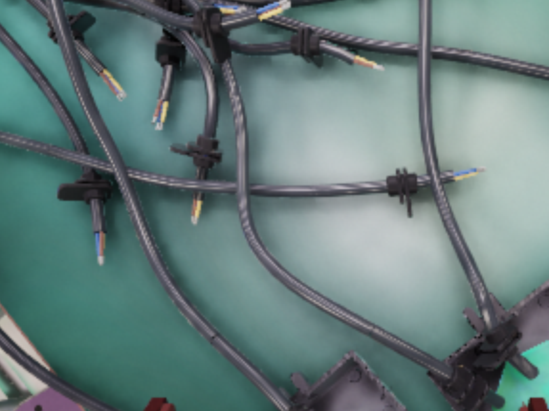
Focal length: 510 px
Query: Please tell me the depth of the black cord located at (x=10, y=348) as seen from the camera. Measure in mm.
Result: 268
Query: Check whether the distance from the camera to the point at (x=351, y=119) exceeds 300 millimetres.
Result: no
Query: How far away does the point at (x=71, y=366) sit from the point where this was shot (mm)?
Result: 270
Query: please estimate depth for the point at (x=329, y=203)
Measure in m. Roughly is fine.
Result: 0.25
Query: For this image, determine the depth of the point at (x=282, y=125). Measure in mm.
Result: 268
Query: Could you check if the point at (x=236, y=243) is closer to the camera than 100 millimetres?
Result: no
